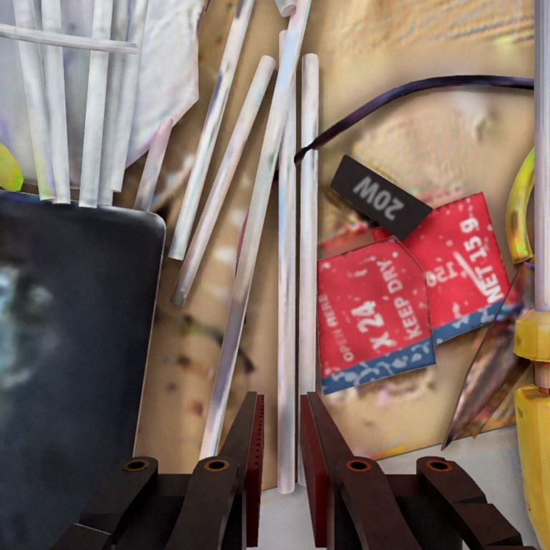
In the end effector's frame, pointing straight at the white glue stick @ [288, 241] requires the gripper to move up.
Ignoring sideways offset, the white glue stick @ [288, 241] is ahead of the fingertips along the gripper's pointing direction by 11 millimetres.
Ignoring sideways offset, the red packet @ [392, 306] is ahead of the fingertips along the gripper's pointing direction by 12 millimetres.
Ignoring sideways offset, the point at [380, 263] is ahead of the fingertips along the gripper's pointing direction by 12 millimetres.
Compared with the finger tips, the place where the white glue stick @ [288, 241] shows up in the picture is higher.
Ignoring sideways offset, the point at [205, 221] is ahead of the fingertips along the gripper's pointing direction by 15 millimetres.
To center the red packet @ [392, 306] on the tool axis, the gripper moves 50 millimetres right and 48 millimetres up.
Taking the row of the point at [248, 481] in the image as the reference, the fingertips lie above it.
